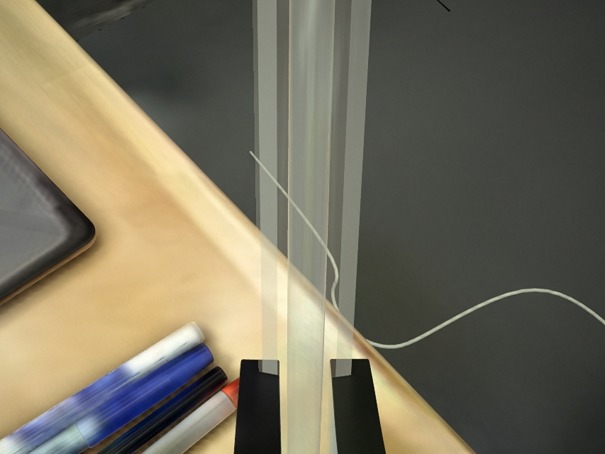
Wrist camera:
How far away does the black marker seen at (152,425) sit from the point where this was shot? A rough figure will do. Spell it out.
twenty-seven centimetres
Assess if the spot at pixel (39,343) is at a larger distance from the camera than the spot at pixel (207,215).
no
what depth is the spot at pixel (22,337) at
A rough figure will do. Spell it out.
thirty centimetres
